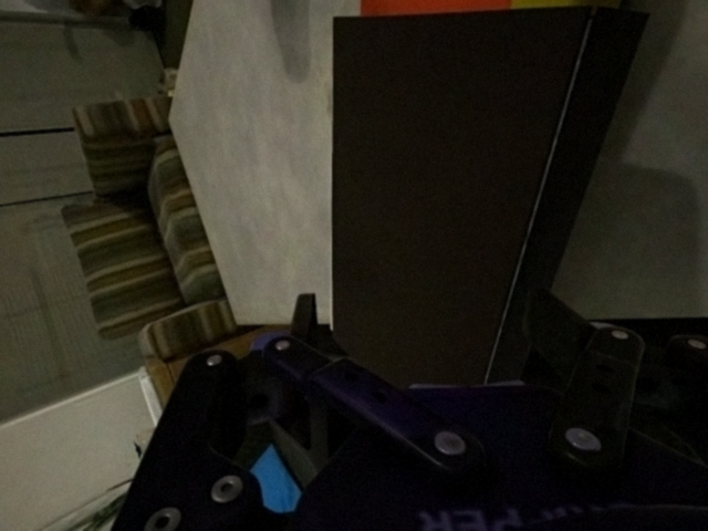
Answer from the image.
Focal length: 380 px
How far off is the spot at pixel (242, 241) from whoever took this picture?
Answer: 75.7 cm
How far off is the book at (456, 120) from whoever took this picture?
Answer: 16.8 cm
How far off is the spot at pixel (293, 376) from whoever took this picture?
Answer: 10.0 cm
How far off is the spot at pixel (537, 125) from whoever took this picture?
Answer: 14.0 cm
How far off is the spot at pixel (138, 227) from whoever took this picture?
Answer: 163.2 cm
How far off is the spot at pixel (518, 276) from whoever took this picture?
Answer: 17.1 cm
